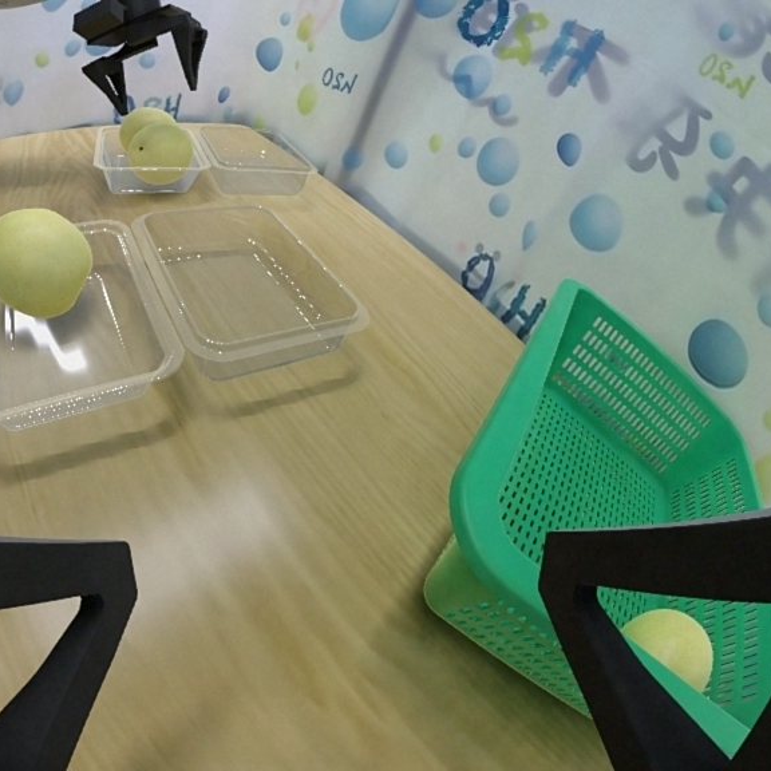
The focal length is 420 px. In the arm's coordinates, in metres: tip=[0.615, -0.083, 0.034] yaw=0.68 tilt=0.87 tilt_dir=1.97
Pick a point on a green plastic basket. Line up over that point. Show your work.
Green plastic basket: pixel (501, 568)
Where the gripper would land: (249, 651)
Offset right in the image ≈ 0.063 m
Offset up in the image ≈ 0.014 m
Image right, in the arm's axes = (cos(yaw), sin(yaw)) = (cos(0.68), sin(0.68)) = (0.778, 0.629)
Image up, in the arm's axes = (-sin(yaw), cos(yaw)) = (-0.629, 0.778)
Move = offset right × image right + offset up × image up = 0.063 × (0.778, 0.629) + 0.014 × (-0.629, 0.778) = (0.040, 0.051) m
New position = tip + move = (0.615, -0.083) + (0.040, 0.051) = (0.655, -0.032) m
Distance to move = √(0.040² + 0.051²) = 0.065 m
Already lined up (within 0.02 m)? 0.065 ≥ 0.02, so no
